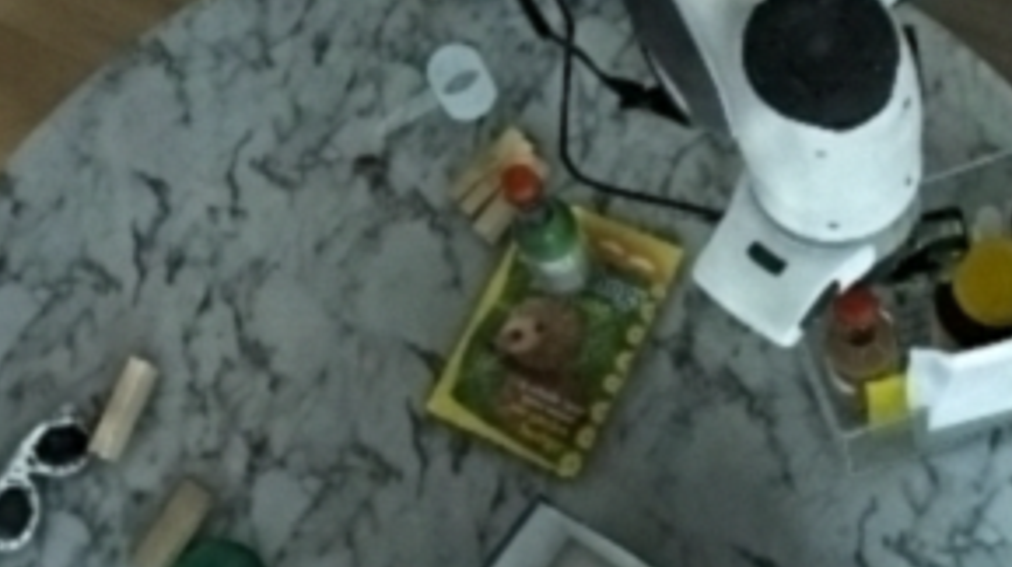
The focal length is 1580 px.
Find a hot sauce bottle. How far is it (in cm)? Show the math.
Location: (870, 362)
Edge pixels: (826, 351), (899, 351)
Apparent size = 899 - 826 = 73 px
Physical size ~ 4.9 cm
Depth = focal length * physical size / apparent size = 1580 * 4.9 / 73 = 106.1 cm
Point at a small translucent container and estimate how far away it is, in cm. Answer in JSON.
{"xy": [456, 64], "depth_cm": 132.5}
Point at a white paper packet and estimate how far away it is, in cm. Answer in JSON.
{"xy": [1006, 376], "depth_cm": 98.6}
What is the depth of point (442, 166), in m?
1.30
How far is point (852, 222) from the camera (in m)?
0.77
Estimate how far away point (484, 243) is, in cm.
126.1
